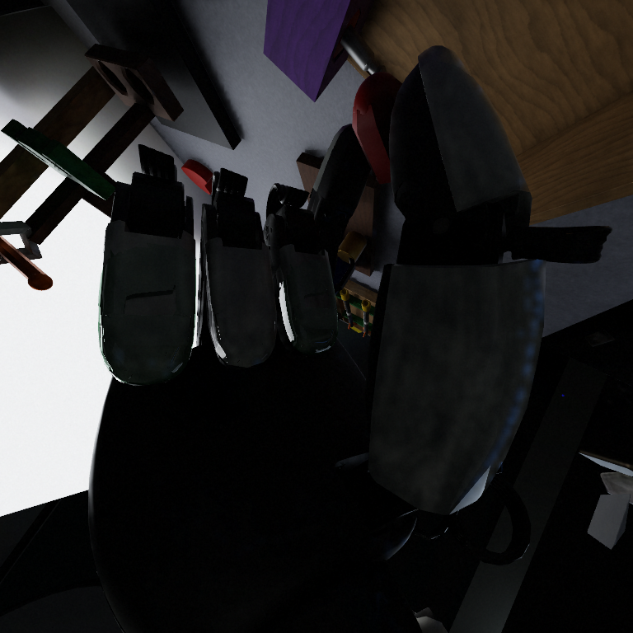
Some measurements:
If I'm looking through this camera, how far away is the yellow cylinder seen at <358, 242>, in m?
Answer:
That's 0.29 m.
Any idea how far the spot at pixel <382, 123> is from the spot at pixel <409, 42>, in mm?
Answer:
They're about 96 mm apart.
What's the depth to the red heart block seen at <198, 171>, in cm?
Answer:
Around 40 cm.
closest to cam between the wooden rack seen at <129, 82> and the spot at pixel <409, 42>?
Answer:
Looks like the spot at pixel <409, 42>.
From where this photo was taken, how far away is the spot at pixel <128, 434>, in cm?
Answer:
Roughly 6 cm.
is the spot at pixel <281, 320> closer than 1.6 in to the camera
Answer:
Nope.
